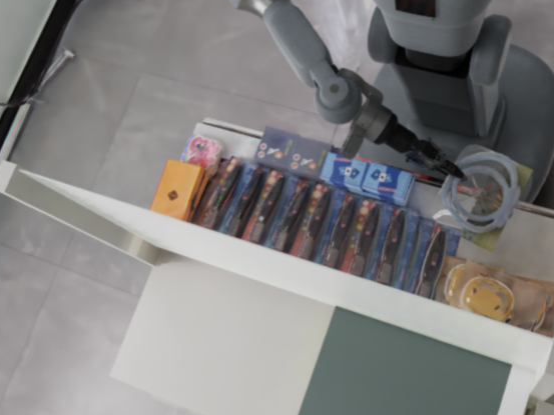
Measured from the camera, the orange box at (178, 181) is 1.70 m away.
The camera is separated from the blue apple slicer pack at (492, 202) by 1.48 m.
The distance from the camera to the tool pack at (305, 194) is 1.65 m.
Relative to the camera, the surface at (344, 97) sits at a depth of 1.44 m.
Looking at the surface at (498, 35) and the surface at (23, 105), the camera sits closer to the surface at (498, 35).
From the viewpoint of this photo, the surface at (171, 373) is 1.69 m away.
distance from the blue apple slicer pack at (492, 202) to the surface at (23, 105) is roughly 2.02 m
